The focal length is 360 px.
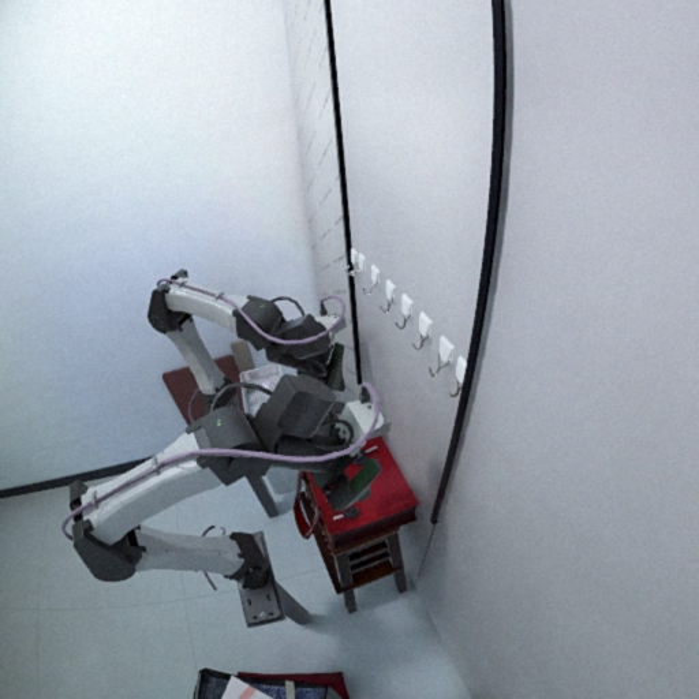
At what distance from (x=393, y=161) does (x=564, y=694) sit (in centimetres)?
78.9

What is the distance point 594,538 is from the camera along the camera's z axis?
24.4 centimetres

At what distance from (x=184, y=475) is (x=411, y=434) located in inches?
17.72

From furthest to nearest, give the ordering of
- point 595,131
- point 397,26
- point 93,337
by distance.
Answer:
point 93,337, point 397,26, point 595,131

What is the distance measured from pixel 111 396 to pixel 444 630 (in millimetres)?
1444

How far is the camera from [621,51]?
0.114 m

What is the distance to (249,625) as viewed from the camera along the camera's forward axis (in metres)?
0.546

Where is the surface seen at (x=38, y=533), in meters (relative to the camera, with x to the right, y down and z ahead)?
(-1.549, 0.916, 1.172)

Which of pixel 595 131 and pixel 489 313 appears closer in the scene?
pixel 595 131

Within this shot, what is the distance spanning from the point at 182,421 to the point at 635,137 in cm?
162.8

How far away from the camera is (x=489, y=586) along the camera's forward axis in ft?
1.563

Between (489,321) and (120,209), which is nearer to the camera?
(489,321)

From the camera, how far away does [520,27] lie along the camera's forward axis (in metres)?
0.170

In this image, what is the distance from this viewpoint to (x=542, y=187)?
22.6 cm

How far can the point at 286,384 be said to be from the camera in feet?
1.365

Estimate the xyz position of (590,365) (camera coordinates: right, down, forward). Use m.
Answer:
(0.180, 0.012, 0.230)

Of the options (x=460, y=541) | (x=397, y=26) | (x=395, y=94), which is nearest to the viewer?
(x=397, y=26)

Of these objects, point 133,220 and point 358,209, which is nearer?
point 358,209

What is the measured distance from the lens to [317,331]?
2.130 feet

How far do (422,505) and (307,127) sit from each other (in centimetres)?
94.7

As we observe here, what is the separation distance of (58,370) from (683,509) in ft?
5.366

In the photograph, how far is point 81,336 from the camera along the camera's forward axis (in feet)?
3.459

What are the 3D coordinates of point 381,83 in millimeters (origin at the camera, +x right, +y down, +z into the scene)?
(43, -354, 394)
